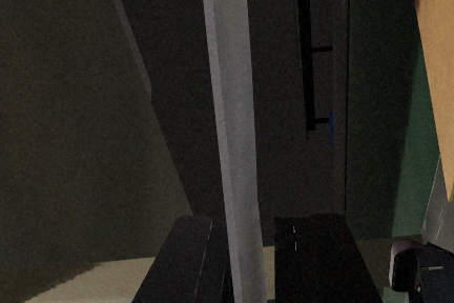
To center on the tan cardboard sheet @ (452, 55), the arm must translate right.
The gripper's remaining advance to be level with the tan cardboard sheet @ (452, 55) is 16.5 in.
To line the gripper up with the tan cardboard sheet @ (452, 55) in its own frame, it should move 5.4 in to the right and 1.3 in down.
